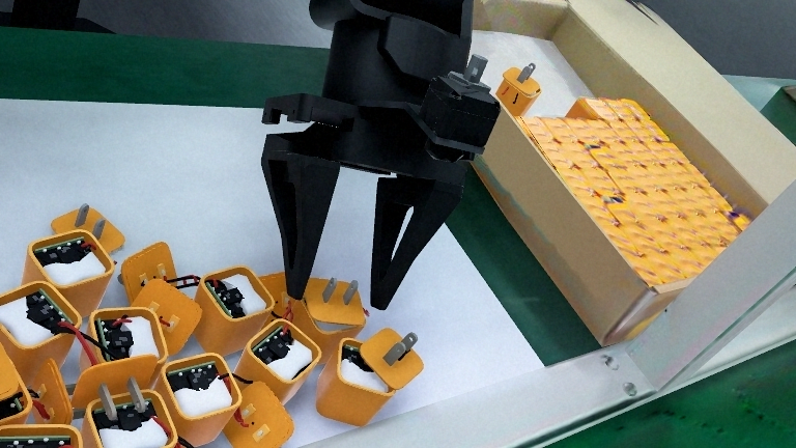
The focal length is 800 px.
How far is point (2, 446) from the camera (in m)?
0.312
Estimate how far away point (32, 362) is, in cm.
35.2
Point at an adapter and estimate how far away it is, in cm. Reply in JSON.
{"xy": [340, 398], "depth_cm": 41.4}
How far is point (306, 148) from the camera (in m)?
0.403
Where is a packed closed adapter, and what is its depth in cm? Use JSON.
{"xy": [699, 229], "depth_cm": 65.9}
